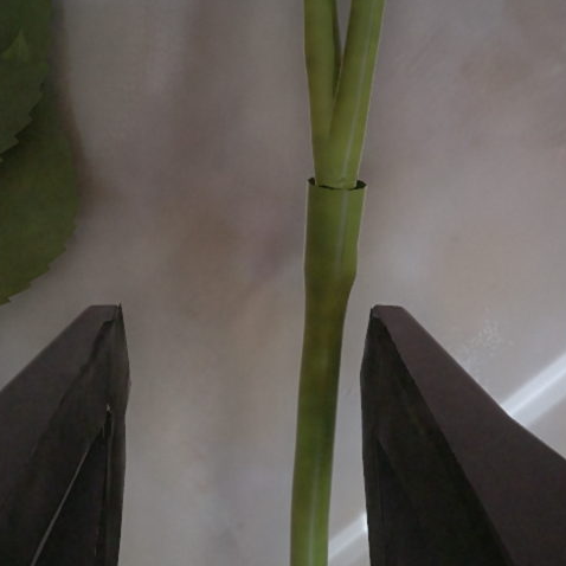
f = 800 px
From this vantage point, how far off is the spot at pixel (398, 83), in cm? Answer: 12.4 centimeters
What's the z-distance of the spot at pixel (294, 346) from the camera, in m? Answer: 0.138 meters
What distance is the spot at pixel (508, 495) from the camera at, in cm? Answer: 6.3 centimeters
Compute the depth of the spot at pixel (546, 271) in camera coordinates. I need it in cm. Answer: 13.5 centimeters
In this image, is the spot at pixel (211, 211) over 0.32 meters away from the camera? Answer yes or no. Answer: no
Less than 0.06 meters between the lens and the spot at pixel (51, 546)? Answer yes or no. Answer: no
